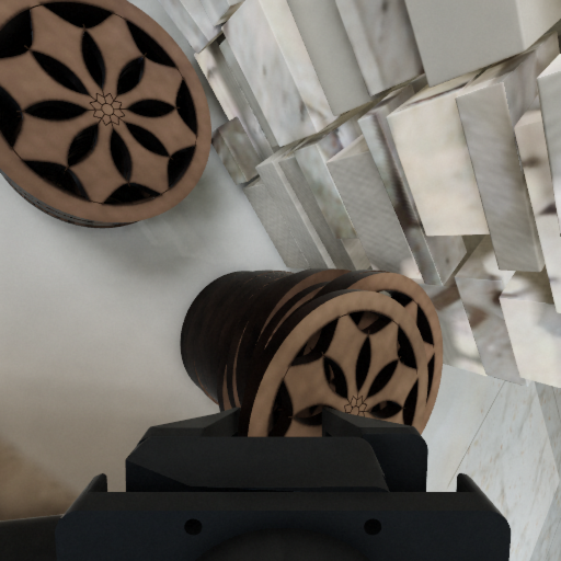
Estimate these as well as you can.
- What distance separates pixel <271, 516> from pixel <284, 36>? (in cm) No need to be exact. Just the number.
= 26
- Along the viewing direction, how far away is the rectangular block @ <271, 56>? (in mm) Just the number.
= 233
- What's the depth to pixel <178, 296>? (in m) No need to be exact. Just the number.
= 0.33
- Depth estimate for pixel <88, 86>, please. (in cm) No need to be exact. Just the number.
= 21
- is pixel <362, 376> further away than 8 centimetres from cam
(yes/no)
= Yes.
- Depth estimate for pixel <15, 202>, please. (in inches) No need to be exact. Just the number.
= 10
